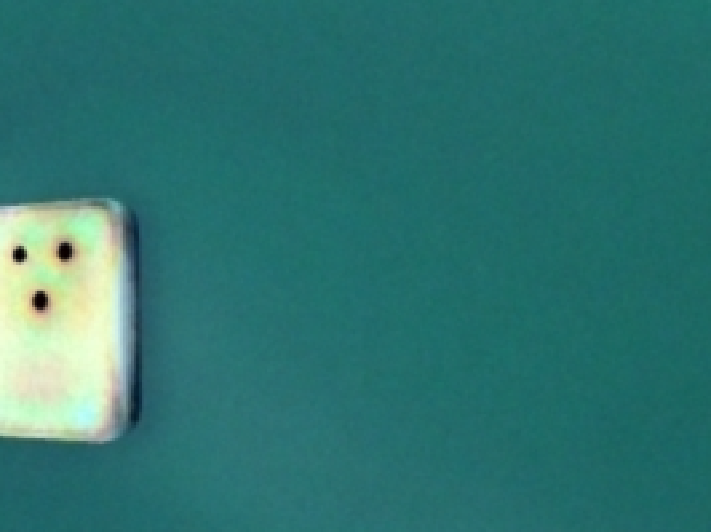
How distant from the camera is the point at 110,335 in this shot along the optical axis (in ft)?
0.508

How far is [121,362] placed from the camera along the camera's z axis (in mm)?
155

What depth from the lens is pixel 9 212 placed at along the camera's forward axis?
0.533ft

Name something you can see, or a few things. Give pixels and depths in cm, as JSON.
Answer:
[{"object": "cream phone back cover", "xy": [6, 354], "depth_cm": 16.1}]

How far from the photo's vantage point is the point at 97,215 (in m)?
0.157

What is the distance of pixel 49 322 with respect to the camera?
15.9 centimetres

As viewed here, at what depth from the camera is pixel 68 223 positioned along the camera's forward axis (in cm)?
15.8

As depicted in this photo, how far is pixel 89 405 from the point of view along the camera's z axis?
155mm
